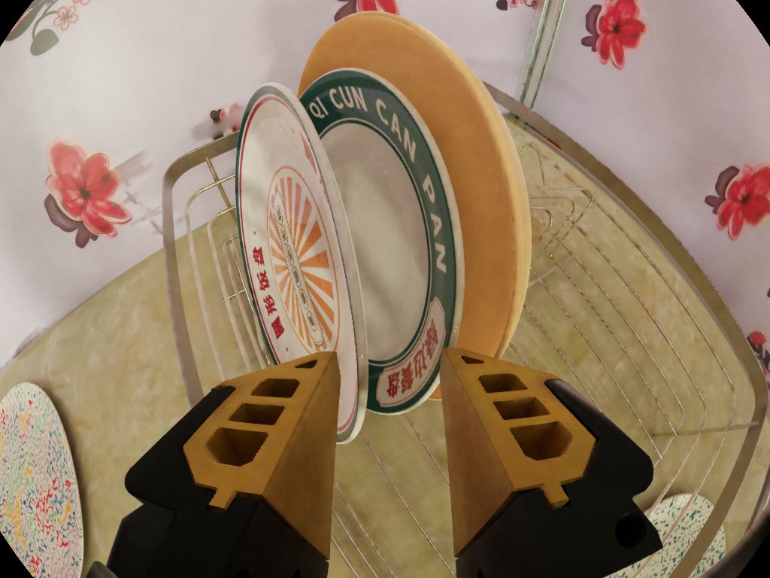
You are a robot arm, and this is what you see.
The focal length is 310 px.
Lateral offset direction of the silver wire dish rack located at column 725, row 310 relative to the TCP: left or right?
right

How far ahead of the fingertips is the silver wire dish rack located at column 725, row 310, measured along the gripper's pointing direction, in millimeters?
~33 mm

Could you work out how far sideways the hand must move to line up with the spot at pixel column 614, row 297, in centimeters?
23.6 cm to the right

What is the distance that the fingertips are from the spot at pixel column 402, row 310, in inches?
~1.8 in

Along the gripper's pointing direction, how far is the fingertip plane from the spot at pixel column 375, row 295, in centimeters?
~6.4 cm

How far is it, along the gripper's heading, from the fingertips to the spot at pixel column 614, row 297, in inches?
~5.9 in

